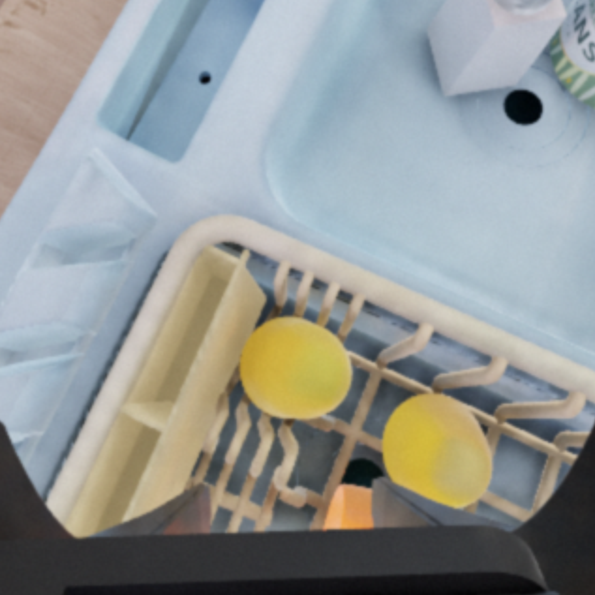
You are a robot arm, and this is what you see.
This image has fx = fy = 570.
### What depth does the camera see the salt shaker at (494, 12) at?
0.192 meters

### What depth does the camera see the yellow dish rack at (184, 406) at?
0.180 meters

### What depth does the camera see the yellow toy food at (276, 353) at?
0.181 meters

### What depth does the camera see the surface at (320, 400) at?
0.172 meters

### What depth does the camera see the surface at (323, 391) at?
0.169 meters

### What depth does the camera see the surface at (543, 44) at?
0.211 meters

